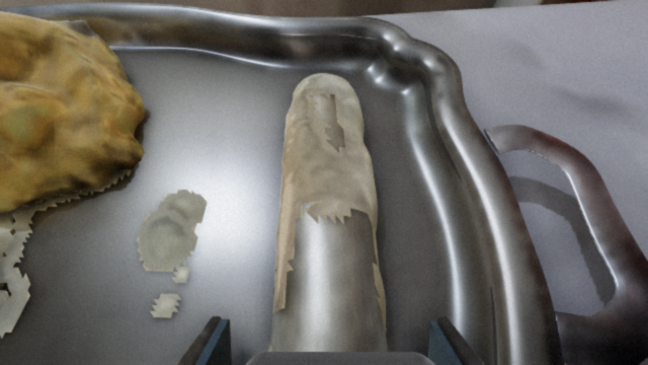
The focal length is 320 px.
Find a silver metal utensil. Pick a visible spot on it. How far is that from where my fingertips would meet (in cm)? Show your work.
Where the fingertips would meet: pixel (329, 345), depth ≈ 11.8 cm
Silver metal utensil: pixel (337, 219), depth ≈ 13.7 cm
Ahead = object depth - fingertip depth = 13.7 - 11.8 = 1.9 cm
Right of the fingertips ≈ 0.4 cm
Down from the fingertips ≈ -4.4 cm
Distance = √(ahead² + right² + down²) = √(1.9² + 0.4² + (-4.4)²) = 4.8 cm
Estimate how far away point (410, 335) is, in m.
0.135
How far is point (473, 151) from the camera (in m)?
0.162
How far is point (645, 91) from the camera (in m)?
0.224
